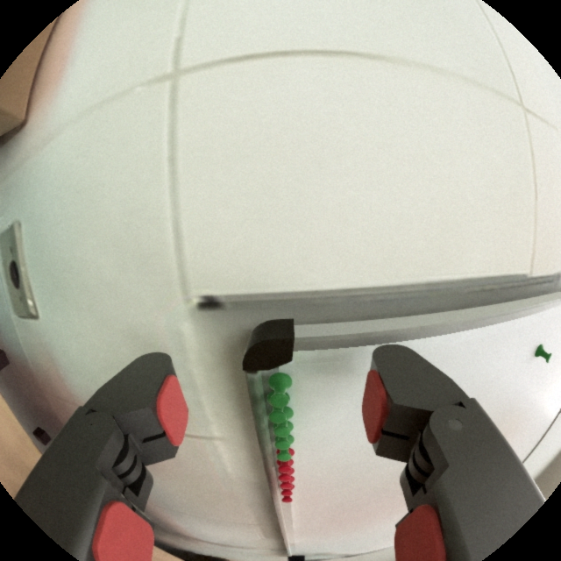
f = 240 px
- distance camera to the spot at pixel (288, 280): 14.9 cm.
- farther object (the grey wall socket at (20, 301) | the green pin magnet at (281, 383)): The grey wall socket.
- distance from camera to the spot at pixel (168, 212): 14.0 cm.
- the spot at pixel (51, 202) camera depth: 13.7 cm.
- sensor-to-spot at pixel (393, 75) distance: 10.8 cm.
